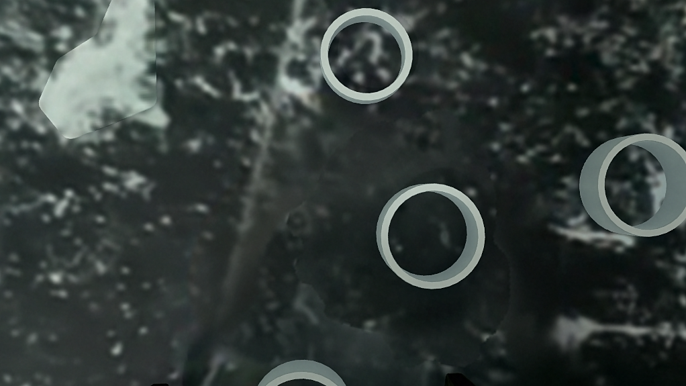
1. If I'm looking through this camera, how far away is the spot at pixel (50, 80)? No need to be exact.
11 cm
2. What's the distance from my viewpoint to the light grey ring seen at (379, 95)? No need to be exact.
11 cm
3. 20 cm: is the spot at pixel (459, 374) farther than that from the camera? Write 1 for yes and 0 for no.
0
